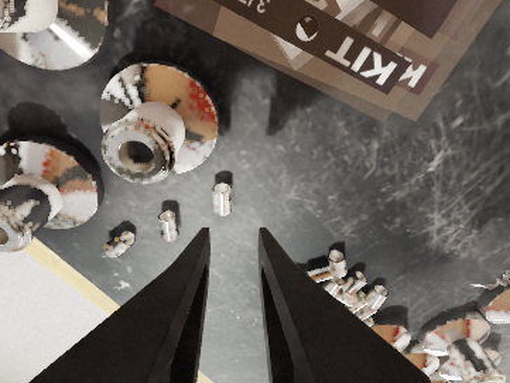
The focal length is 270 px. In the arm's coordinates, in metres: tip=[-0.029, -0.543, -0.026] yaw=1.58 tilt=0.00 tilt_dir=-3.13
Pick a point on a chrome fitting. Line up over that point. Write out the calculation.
Chrome fitting: at (181, 113)
Spot straight below the gripper: (234, 182)
Error right in the picture ≈ -0.024 m
Error up in the picture ≈ 0.046 m
Picture right, in the arm's axes = (cos(yaw), sin(yaw)) = (cos(1.58), sin(1.58)) = (-0.009, 1.000)
Picture up, in the arm's axes = (-sin(yaw), cos(yaw)) = (-1.000, -0.009)
Move = error right × picture right + error up × picture up = -0.024 × (-0.009, 1.000) + 0.046 × (-1.000, -0.009) = (-0.046, -0.024) m
New position = tip + move = (-0.029, -0.543) + (-0.046, -0.024) = (-0.075, -0.567) m
Distance to move = √((-0.046)² + (-0.024)²) = 0.052 m
Already lined up (within 0.02 m)? 0.052 ≥ 0.02, so no
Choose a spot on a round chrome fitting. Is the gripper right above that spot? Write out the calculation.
Round chrome fitting: at (23, 177)
Spot straight below the gripper: (234, 182)
Error right in the picture ≈ -0.103 m
Error up in the picture ≈ 0.014 m
Picture right, in the arm's axes = (cos(yaw), sin(yaw)) = (cos(1.58), sin(1.58)) = (-0.009, 1.000)
Picture up, in the arm's axes = (-sin(yaw), cos(yaw)) = (-1.000, -0.009)
Move = error right × picture right + error up × picture up = -0.103 × (-0.009, 1.000) + 0.014 × (-1.000, -0.009) = (-0.013, -0.103) m
New position = tip + move = (-0.029, -0.543) + (-0.013, -0.103) = (-0.042, -0.646) m
Distance to move = √((-0.013)² + (-0.103)²) = 0.104 m
Lined up (within 0.02 m)? 0.104 ≥ 0.02, so no
